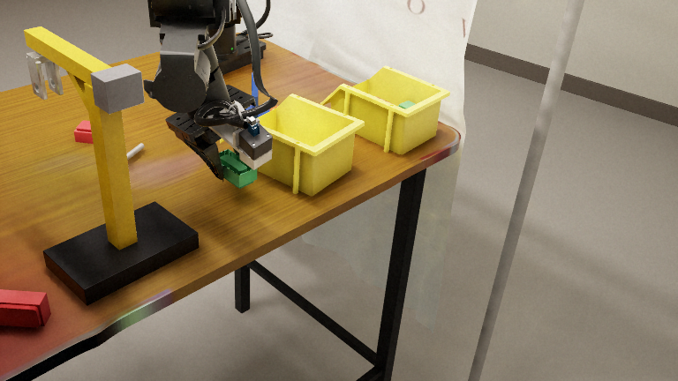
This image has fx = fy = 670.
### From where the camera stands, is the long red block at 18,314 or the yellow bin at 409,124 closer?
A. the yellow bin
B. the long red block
B.

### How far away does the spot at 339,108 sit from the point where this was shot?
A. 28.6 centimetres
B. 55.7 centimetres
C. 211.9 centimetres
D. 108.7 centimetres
D.

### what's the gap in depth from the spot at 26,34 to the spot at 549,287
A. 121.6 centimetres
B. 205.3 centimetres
A.

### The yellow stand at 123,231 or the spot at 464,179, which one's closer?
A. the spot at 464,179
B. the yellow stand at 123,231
B.

